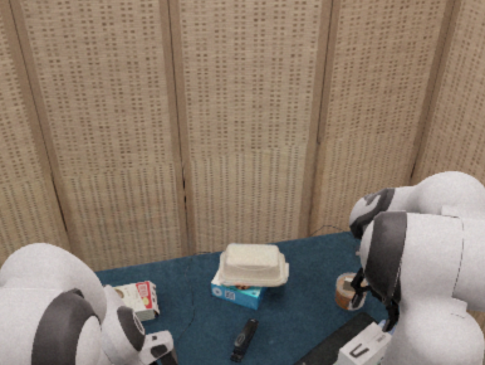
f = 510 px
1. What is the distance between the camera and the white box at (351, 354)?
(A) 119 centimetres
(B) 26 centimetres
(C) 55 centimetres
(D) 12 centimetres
A
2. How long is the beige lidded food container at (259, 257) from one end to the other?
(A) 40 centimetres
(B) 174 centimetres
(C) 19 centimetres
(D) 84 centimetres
C
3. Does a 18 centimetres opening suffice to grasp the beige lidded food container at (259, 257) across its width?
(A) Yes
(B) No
A
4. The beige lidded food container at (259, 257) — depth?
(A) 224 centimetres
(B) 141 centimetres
B
